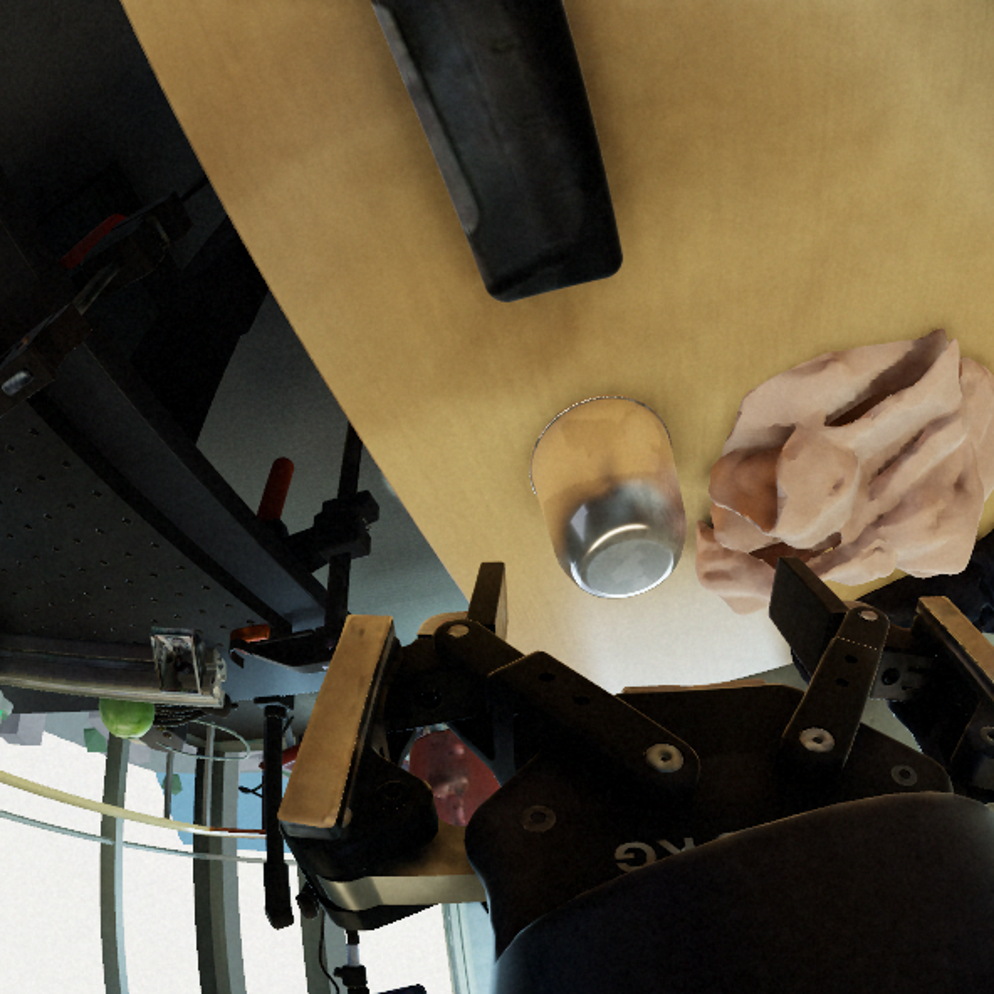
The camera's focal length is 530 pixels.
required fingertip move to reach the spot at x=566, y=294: 23 mm to the left, 90 mm up, 47 mm forward.
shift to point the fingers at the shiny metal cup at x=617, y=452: 1 mm to the left, 26 mm up.
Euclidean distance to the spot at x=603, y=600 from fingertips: 225 mm.
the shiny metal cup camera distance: 217 mm.
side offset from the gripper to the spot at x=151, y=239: 201 mm to the left.
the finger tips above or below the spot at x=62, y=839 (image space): Above.
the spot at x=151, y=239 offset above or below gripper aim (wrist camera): 133 mm up.
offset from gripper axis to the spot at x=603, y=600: 14 mm to the right, 116 mm down.
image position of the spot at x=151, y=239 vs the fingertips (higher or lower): Higher.
